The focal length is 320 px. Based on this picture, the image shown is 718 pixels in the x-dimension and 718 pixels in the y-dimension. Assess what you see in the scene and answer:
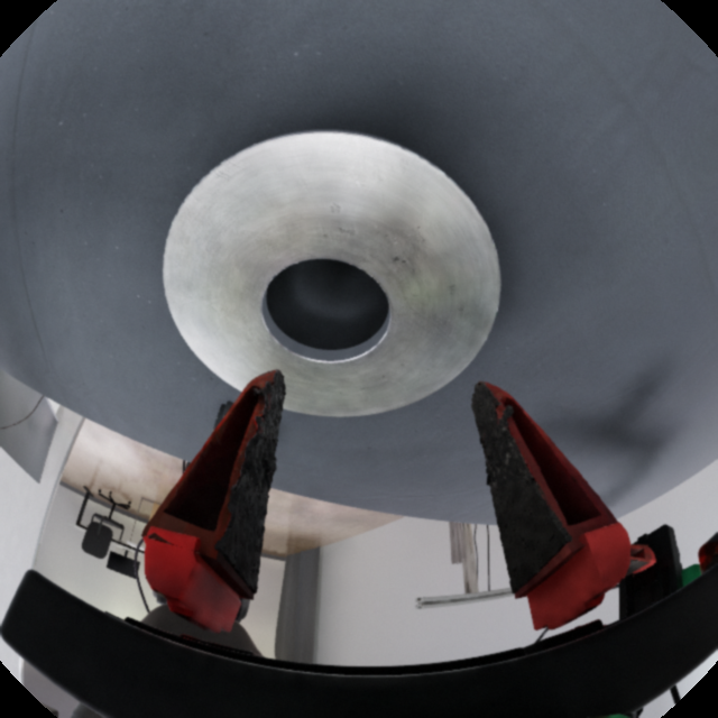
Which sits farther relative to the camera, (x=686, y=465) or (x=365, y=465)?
(x=686, y=465)

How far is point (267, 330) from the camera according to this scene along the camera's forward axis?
130mm

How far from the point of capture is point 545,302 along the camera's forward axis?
0.508 ft

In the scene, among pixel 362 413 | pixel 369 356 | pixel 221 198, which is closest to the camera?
pixel 221 198

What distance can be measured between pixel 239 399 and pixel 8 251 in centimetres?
23.5

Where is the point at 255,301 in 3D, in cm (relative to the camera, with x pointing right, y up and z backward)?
(-4.0, 2.2, -11.9)

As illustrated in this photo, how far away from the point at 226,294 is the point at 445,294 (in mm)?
84

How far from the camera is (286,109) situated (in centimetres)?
9.4

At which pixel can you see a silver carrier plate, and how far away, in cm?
(318, 206), 9.2 cm

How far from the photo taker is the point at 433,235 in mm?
98

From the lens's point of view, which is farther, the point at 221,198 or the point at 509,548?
the point at 221,198

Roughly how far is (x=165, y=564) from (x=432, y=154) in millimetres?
145

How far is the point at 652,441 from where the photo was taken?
0.949ft

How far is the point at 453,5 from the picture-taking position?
0.06 metres

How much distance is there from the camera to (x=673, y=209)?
0.10 metres

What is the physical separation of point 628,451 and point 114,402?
581 mm

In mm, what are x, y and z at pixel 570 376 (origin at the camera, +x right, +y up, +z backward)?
(152, -13, -198)

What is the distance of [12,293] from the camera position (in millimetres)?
145
